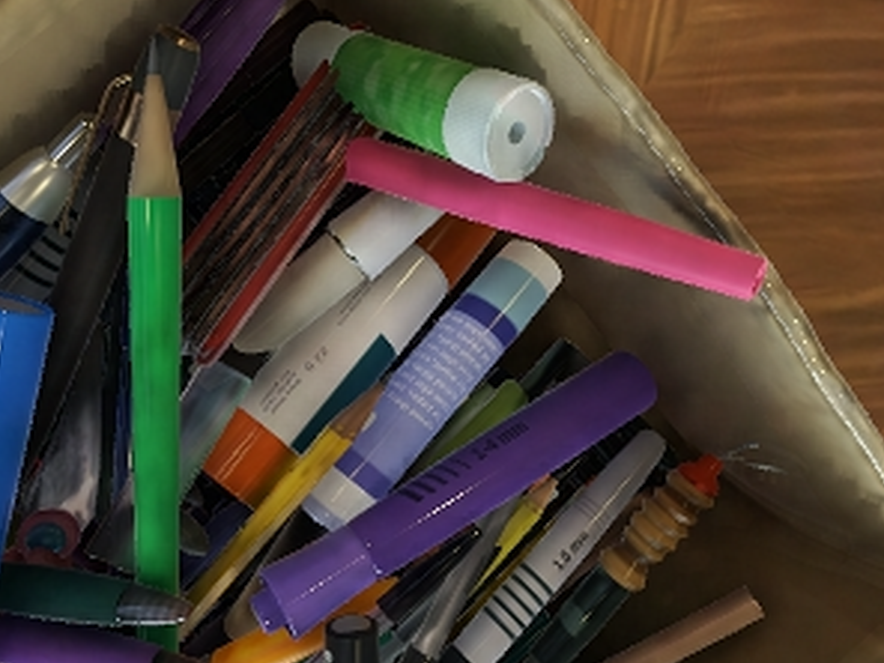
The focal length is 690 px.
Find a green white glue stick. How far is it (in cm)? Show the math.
Pixel: (380, 91)
Opposite edges: (355, 111), (378, 36)
Size in pixels = √((378 − 355)² + (111 − 36)²) = 78 px
Actual size ≈ 1.7 cm
Depth = focal length × actual size ÷ size in pixels = 690 × 1.7 ÷ 78 = 15.0 cm
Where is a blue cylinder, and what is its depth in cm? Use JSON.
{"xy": [7, 341], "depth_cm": 12.8}
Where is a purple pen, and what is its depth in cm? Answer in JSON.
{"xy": [52, 658], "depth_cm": 15.1}
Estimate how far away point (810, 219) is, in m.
0.241
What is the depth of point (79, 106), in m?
0.144
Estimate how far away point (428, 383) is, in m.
0.179
